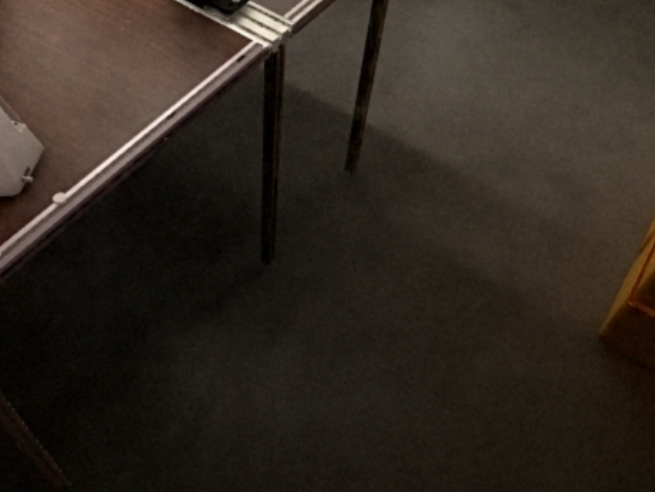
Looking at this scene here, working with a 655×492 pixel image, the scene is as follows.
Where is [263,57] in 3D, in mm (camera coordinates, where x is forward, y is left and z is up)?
(1254, 120, 347)

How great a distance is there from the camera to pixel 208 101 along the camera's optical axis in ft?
3.86

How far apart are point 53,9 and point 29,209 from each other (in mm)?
479

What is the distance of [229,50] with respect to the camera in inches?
48.45

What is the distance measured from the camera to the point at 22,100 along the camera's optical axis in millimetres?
1114

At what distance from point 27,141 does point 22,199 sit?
0.292 ft

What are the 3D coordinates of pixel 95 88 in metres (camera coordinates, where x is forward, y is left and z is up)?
(1.144, 0.396, 0.268)

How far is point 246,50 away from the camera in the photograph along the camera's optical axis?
1231 mm

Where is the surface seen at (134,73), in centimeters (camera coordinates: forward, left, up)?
(117.5, 33.9, 30.1)

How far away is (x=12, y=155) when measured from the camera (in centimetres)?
97.0

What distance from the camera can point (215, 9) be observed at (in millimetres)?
1293

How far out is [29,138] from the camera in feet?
3.31

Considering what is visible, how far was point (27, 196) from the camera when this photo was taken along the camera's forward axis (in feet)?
3.28

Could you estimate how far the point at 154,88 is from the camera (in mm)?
1157
